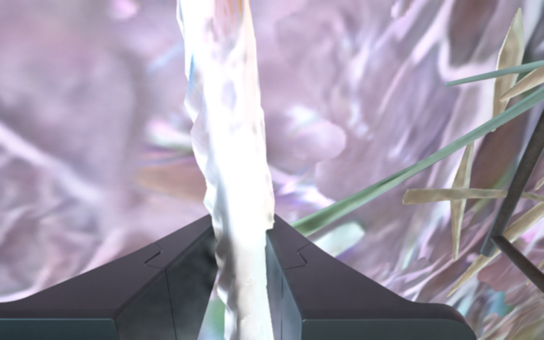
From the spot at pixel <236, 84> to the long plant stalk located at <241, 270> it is 5.6 cm.
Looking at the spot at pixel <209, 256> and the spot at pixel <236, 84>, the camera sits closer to the spot at pixel <236, 84>.
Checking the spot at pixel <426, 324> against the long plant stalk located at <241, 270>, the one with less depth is the spot at pixel <426, 324>.
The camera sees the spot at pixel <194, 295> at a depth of 10.3 cm.
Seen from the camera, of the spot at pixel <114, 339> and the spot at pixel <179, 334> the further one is the spot at pixel <179, 334>.
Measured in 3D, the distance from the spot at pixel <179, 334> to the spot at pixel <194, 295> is 1.2 cm.
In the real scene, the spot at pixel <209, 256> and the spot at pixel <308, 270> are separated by 4.4 cm, point to point.
